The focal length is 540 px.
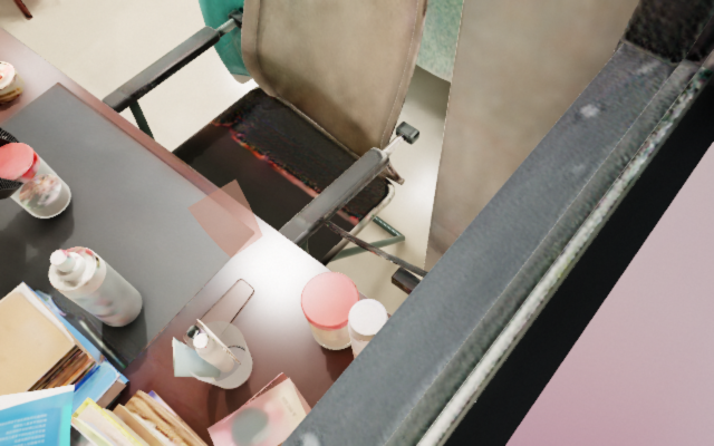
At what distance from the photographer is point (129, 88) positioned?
1130 mm

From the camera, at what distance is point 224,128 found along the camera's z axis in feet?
4.42

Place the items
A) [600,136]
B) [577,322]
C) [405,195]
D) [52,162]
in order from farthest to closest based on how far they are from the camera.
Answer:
[405,195], [52,162], [600,136], [577,322]

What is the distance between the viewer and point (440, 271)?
36.4 cm

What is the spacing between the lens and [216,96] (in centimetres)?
197.4

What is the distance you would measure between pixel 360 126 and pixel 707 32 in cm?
80.1

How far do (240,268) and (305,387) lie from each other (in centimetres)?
20.4

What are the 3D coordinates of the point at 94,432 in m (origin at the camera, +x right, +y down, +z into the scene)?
(-0.259, 0.206, 0.533)

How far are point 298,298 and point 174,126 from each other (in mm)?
1345

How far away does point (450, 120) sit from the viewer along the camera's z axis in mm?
743

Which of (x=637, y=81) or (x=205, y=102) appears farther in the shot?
(x=205, y=102)

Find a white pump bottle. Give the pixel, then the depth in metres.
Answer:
[109,308], 0.715 metres

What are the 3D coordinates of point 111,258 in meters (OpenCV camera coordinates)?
(-0.375, 0.054, 0.824)

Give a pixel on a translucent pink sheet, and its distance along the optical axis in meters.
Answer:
(230, 204), 0.696 meters

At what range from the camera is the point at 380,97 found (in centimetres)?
104.9

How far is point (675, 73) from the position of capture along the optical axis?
412 mm

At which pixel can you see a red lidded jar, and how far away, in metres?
[37, 193], 0.800 metres

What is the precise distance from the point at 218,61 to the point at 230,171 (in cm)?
94.3

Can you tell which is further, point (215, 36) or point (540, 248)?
point (215, 36)

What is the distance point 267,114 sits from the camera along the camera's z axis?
136.2cm
